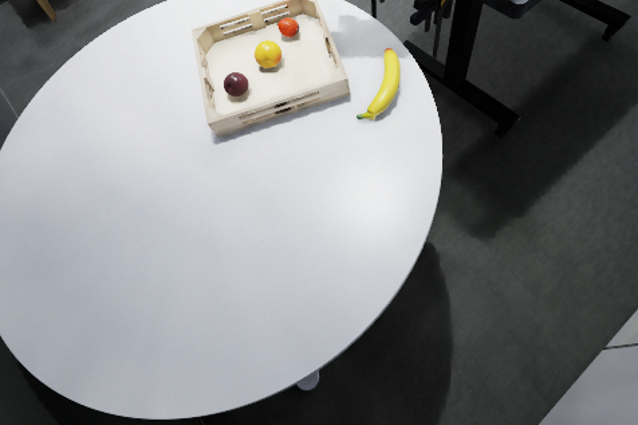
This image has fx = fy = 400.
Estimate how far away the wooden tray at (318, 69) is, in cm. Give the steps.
Physical size ≈ 30.3 cm
Edges: (201, 84), (333, 41)
Apparent size = sqrt((333 - 201)^2 + (84 - 41)^2) = 139 px
Distance from the camera = focal length * physical size / apparent size = 400 * 30.3 / 139 = 87.2 cm
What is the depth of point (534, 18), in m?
1.802
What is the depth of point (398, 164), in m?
0.763
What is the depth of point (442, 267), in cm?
139.9
